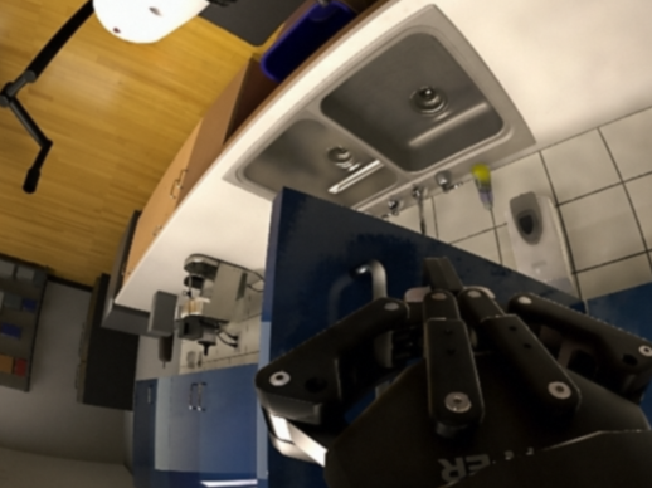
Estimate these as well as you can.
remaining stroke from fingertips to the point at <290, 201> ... 58 mm
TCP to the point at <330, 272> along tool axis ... 41 mm
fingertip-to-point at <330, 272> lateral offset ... Left: 54 mm
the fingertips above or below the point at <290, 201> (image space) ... Below
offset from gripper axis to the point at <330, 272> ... Left: 54 mm; down: 16 mm
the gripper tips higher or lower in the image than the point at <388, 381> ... Higher
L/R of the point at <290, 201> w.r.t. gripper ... Left
